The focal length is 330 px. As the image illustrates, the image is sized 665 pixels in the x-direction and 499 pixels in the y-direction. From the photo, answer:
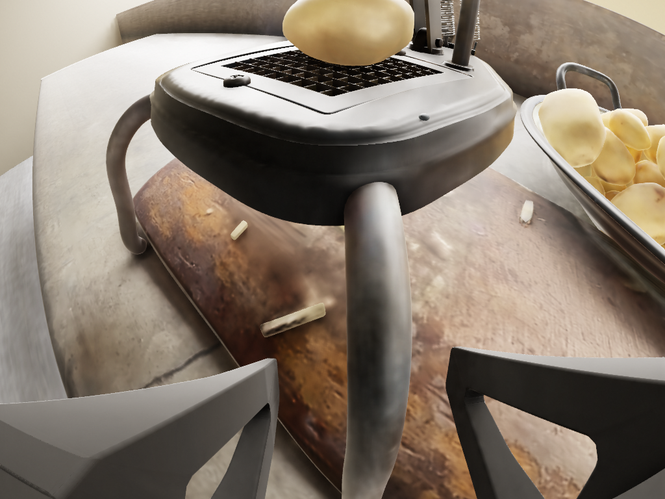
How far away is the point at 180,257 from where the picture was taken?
25.4 centimetres

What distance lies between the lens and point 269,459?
0.072m

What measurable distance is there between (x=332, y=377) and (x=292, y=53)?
8.04 inches

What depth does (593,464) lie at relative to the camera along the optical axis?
114 mm

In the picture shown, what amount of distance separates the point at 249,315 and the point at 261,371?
0.149 meters

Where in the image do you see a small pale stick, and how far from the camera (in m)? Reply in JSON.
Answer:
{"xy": [302, 319], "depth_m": 0.198}

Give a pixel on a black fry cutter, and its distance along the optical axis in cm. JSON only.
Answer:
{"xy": [276, 141], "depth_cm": 9.7}

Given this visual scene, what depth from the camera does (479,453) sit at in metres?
0.063

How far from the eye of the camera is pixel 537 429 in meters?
0.136

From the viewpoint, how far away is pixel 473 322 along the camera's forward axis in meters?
0.186

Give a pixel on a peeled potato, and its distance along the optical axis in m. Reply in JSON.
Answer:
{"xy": [580, 147], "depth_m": 0.270}

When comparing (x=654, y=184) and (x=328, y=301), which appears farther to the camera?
(x=654, y=184)

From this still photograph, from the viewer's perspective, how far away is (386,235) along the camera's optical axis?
0.087 metres

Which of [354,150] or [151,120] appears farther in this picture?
[151,120]

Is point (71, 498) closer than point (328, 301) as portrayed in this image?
Yes

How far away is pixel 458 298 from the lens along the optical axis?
0.659ft

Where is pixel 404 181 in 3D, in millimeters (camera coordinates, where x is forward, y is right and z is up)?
(103, 23, 22)

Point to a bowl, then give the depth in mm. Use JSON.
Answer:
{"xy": [585, 195], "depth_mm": 243}

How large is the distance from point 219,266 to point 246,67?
141 mm

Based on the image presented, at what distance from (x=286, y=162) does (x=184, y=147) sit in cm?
6.1

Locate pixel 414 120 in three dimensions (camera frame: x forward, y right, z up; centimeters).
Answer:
(10.7, 2.8, 4.5)
